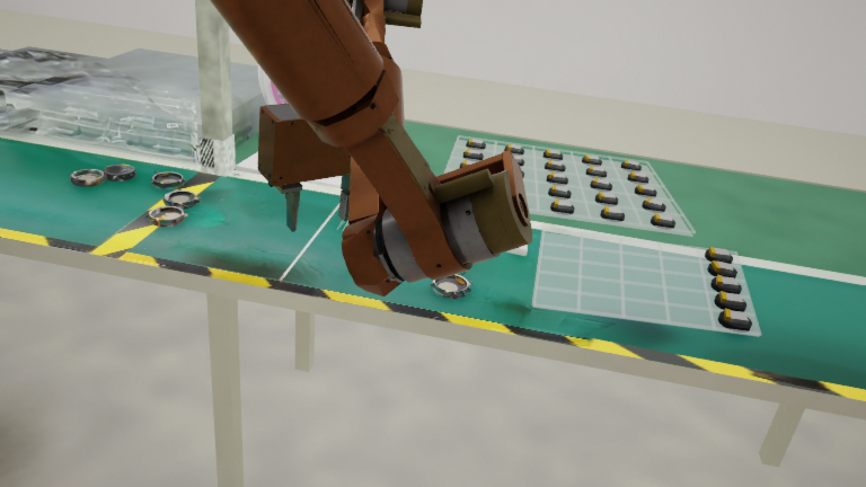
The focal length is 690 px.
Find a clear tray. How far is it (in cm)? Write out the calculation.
Pixel: (642, 283)
Edges: (536, 266), (749, 293)
Size in pixels = √((749 - 536)² + (293 - 266)²) = 215 px
Physical size ≈ 29.7 cm
Depth = focal length × physical size / size in pixels = 690 × 29.7 / 215 = 95.3 cm
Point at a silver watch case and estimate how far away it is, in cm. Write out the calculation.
Pixel: (161, 218)
Edges: (145, 216), (184, 216)
Size in pixels = 184 - 145 = 39 px
Physical size ≈ 5.3 cm
Depth = focal length × physical size / size in pixels = 690 × 5.3 / 39 = 93.8 cm
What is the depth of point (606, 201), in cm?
119.1
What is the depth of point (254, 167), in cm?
115.9
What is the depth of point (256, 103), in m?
1.312
